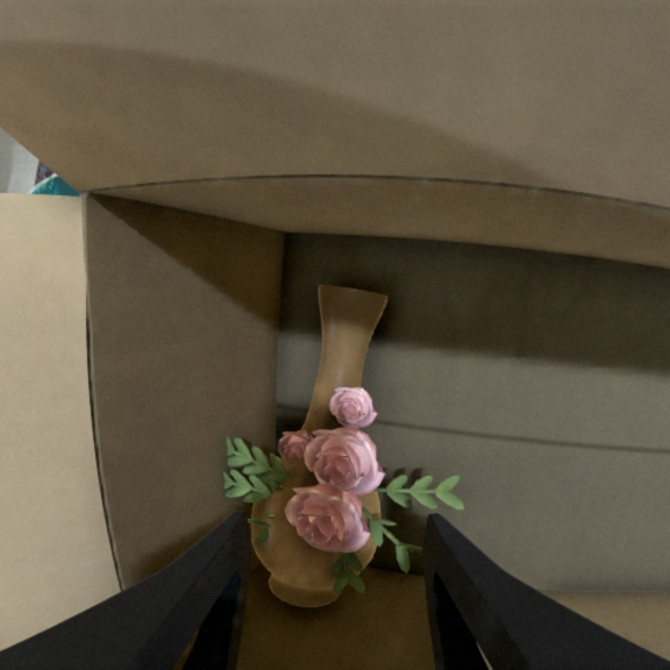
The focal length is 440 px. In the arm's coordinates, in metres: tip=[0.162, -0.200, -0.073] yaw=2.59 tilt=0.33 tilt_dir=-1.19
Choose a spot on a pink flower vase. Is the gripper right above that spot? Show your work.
Pink flower vase: at (293, 519)
Where the gripper would land: (362, 486)
Offset right in the picture ≈ -0.021 m
Offset up in the picture ≈ -0.014 m
Picture right, in the arm's axes = (cos(yaw), sin(yaw)) = (cos(2.59), sin(2.59)) = (-0.852, 0.524)
Picture up, in the arm's axes = (-sin(yaw), cos(yaw)) = (-0.524, -0.852)
Move = offset right * picture right + offset up * picture up = -0.021 * (-0.852, 0.524) + (-0.014) * (-0.524, -0.852) = (0.025, 0.001) m
Target = tip + move = (0.162, -0.200) + (0.025, 0.001) = (0.187, -0.199) m
Distance to move = sqrt(0.025^2 + 0.001^2) = 0.025 m
Lined up (within 0.02 m)? 0.025 >= 0.02, so no
